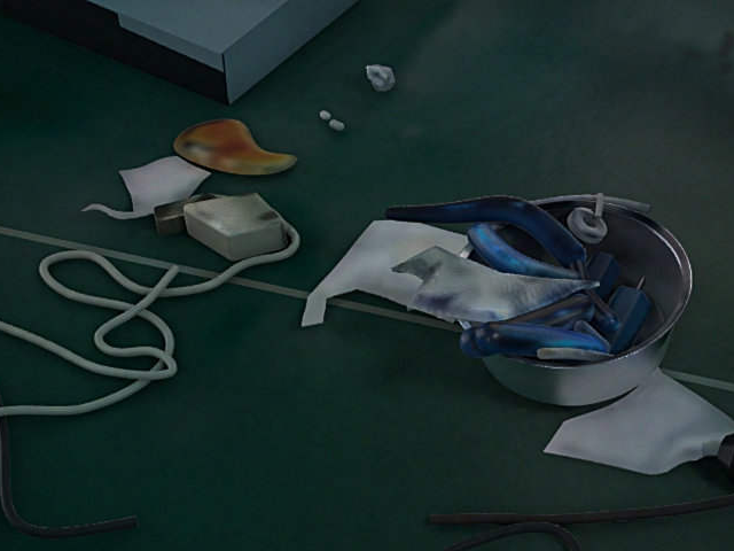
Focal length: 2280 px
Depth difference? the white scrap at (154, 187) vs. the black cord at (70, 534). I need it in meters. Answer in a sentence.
Along the optical axis, the white scrap at (154, 187) lies beyond the black cord at (70, 534) by 0.22m.
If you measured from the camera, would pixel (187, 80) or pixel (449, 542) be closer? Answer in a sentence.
Comparing how far pixel (187, 80) and pixel (449, 542) are from the camera, the nearer is pixel (449, 542).
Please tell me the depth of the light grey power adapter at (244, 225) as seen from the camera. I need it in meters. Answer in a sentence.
As far as I can tell, the light grey power adapter at (244, 225) is 1.45m from the camera.
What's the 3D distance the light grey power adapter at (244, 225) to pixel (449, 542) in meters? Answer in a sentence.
The segment joining the light grey power adapter at (244, 225) and pixel (449, 542) has a length of 0.28m.
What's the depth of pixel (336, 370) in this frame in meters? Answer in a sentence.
Measured from the camera, pixel (336, 370) is 1.38m away.
